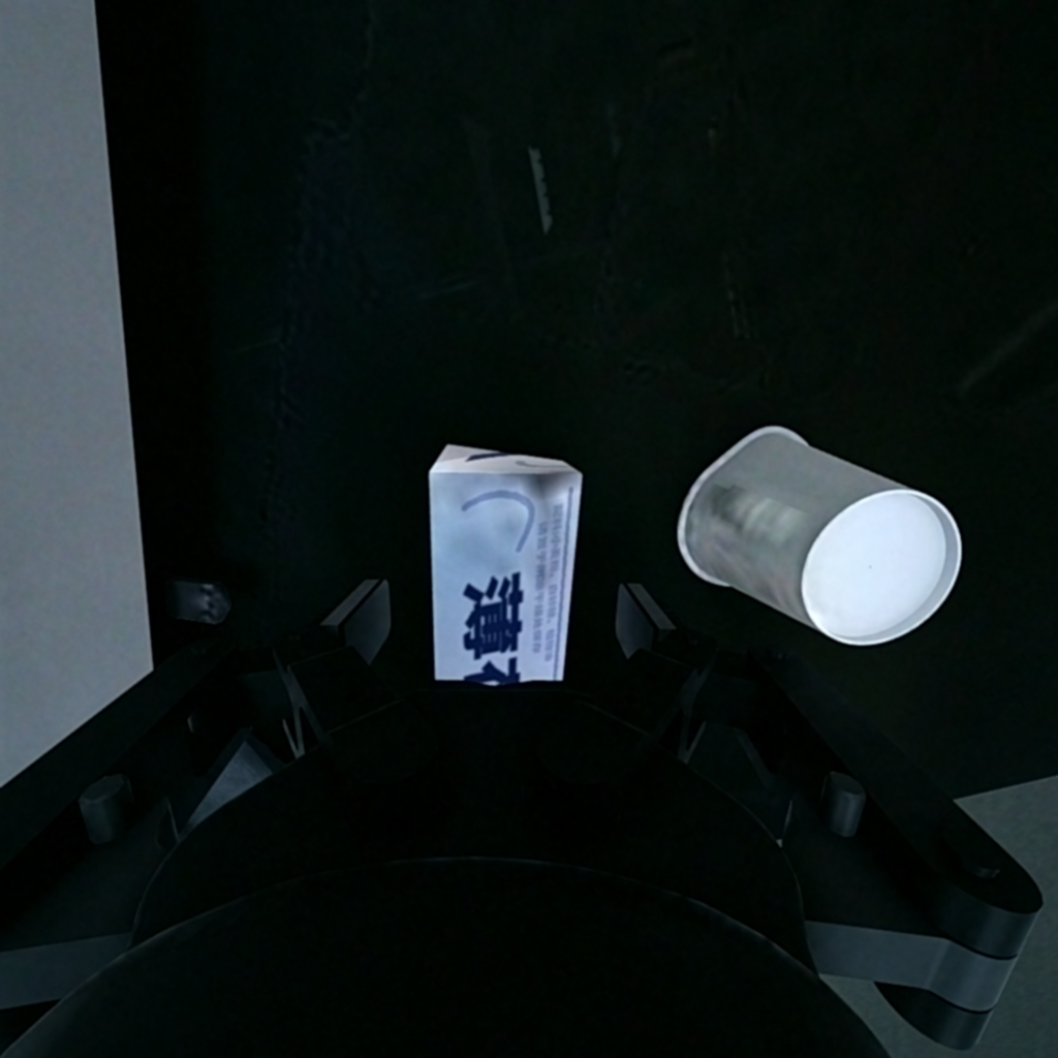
- the white paper cup at x=850, y=539 breadth: 2.4 inches
